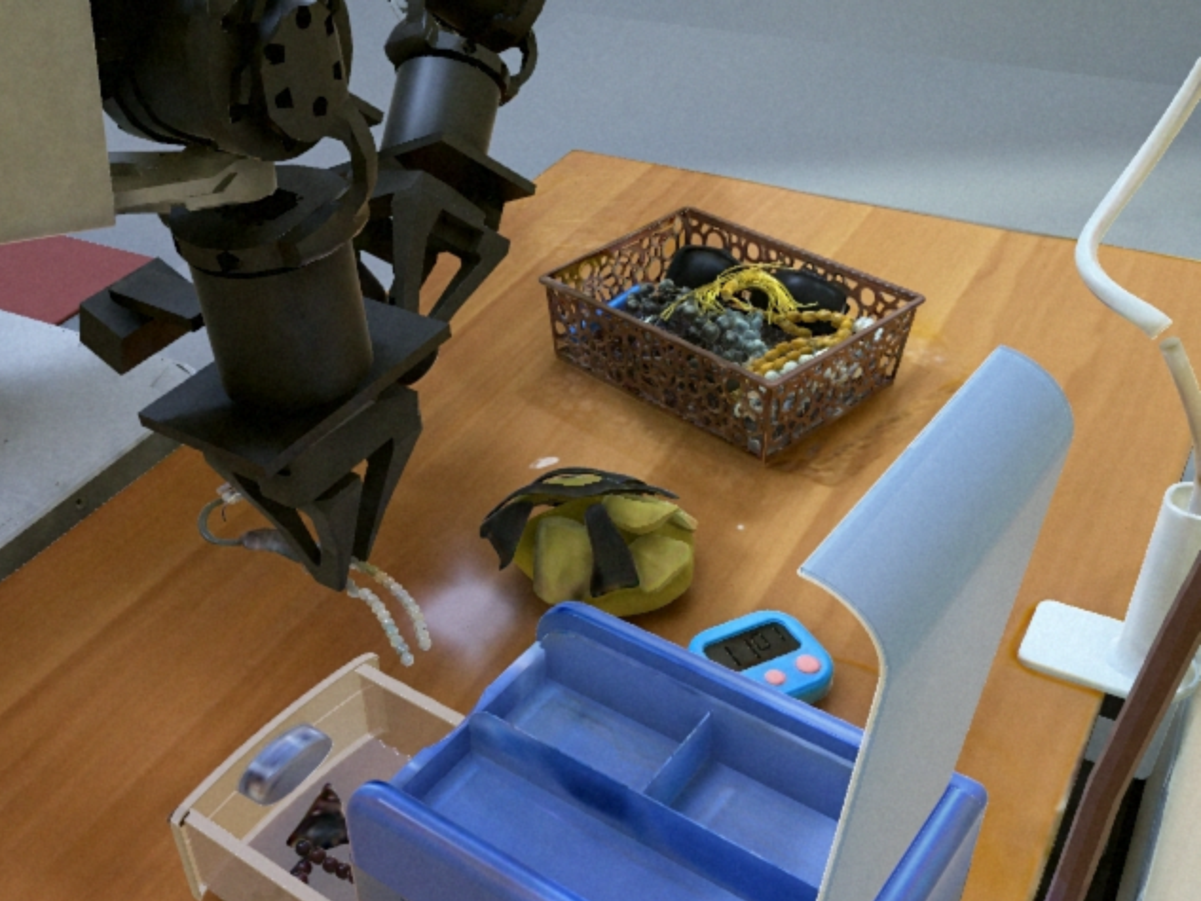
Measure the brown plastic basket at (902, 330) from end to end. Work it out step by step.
Physical size ≈ 24.2 cm
Endpoints: (554, 268), (878, 393)
Size in pixels = sqrt((878 - 554)^2 + (393 - 268)^2) = 347 px
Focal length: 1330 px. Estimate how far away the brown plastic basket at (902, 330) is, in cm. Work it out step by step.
Depth = focal length * physical size / size in pixels = 1330 * 24.2 / 347 = 92.8 cm
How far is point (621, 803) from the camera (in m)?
0.47
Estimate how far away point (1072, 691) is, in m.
0.69
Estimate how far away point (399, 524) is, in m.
0.83
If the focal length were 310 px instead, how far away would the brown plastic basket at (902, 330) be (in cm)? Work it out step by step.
Depth = focal length * physical size / size in pixels = 310 * 24.2 / 347 = 21.6 cm
